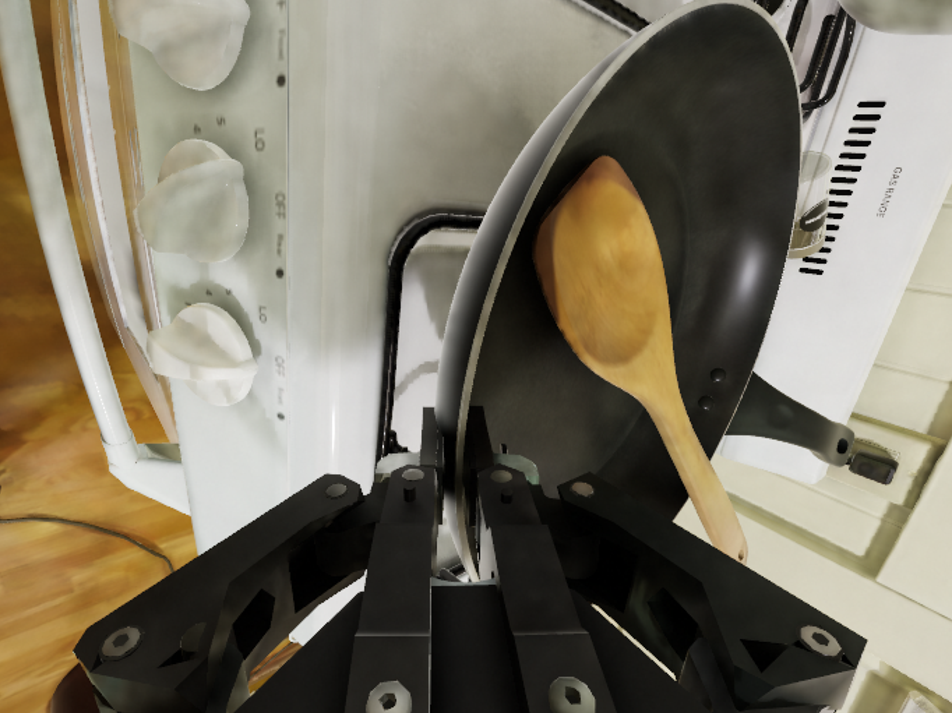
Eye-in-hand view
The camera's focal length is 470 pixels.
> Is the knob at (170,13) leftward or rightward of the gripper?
That's left.
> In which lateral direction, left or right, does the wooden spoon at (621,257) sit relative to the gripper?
Right, as far as I can tell.
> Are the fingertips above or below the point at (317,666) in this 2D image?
The fingertips appear above the point at (317,666) in the 2D image.
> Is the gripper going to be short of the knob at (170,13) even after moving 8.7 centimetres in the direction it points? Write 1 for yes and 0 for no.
0
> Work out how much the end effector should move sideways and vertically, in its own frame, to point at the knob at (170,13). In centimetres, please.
Move 10 centimetres left and 13 centimetres up.
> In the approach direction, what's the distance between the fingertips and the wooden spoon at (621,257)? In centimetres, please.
Roughly 7 centimetres.
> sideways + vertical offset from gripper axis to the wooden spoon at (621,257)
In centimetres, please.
It's 8 centimetres right and 5 centimetres up.
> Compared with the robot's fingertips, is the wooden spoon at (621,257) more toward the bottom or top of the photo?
The wooden spoon at (621,257) is closer to the top edge than the robot's fingertips.
